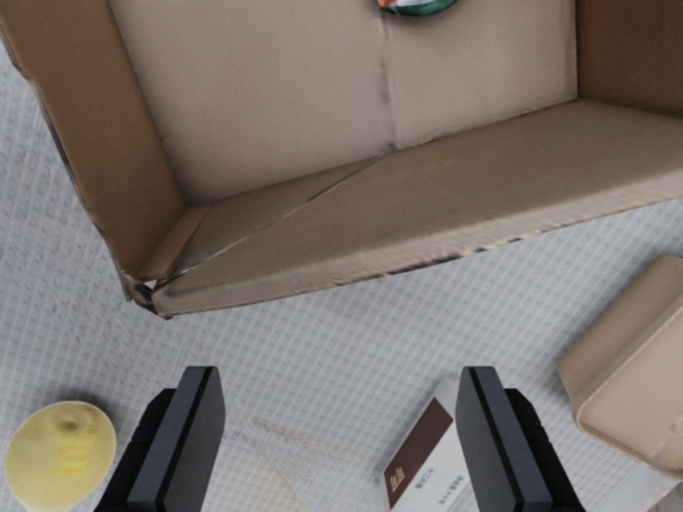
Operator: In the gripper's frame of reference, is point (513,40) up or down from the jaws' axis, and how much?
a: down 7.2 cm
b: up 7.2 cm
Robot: b
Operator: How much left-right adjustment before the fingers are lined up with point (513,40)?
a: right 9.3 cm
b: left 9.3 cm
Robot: a
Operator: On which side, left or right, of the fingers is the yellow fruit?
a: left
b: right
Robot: a
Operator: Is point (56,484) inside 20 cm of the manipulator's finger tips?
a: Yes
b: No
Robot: b
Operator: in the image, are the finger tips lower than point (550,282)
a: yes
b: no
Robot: a
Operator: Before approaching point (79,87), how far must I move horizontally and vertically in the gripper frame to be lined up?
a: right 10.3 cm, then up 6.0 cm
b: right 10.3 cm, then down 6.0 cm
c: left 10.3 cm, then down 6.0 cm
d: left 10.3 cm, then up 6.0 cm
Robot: d
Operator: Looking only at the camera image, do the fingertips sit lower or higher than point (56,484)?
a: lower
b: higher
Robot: b
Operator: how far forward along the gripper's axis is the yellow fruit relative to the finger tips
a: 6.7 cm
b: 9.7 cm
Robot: b
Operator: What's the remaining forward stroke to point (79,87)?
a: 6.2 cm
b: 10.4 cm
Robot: b
